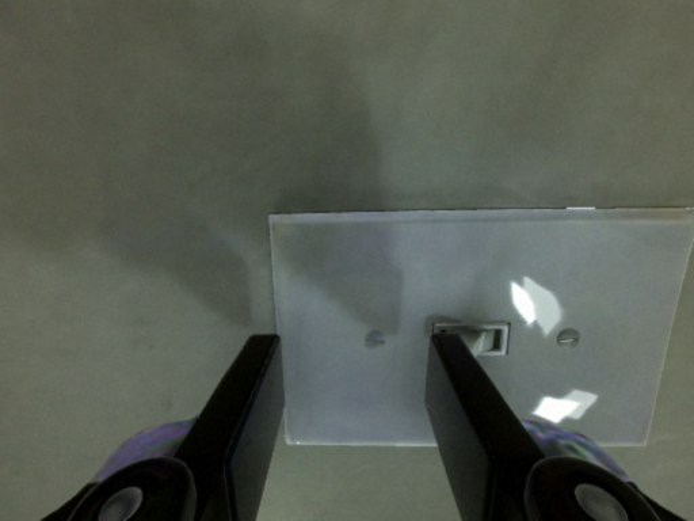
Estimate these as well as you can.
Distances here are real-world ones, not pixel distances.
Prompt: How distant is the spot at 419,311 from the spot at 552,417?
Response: It comes to 5.8 cm.

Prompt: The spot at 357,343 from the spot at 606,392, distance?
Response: Roughly 8.2 cm in a straight line.

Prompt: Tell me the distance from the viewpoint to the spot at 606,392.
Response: 10.0 cm or so.

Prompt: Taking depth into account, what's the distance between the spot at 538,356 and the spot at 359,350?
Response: They're about 5.7 cm apart.

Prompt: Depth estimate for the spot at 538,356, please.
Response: 9.9 cm from the camera.

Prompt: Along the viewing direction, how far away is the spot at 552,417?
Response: 10.2 cm from the camera.

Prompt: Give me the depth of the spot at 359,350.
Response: 10.0 cm.

